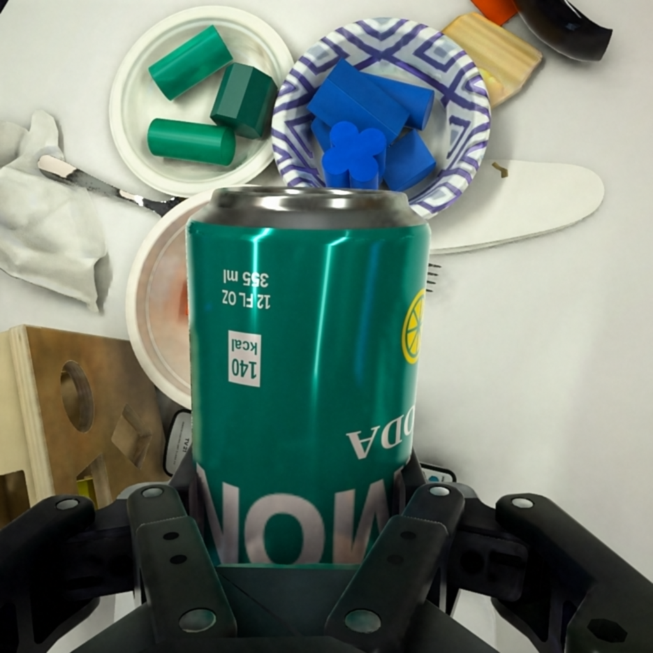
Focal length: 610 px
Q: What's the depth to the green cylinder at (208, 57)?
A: 45.7 cm
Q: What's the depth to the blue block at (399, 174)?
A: 42.9 cm
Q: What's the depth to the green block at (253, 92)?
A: 43.7 cm
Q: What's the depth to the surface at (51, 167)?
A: 49.5 cm
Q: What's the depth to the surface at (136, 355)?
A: 40.8 cm
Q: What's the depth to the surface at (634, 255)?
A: 41.3 cm
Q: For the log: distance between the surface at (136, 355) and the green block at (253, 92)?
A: 20.4 cm
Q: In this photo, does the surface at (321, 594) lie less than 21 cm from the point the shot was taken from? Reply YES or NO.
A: YES
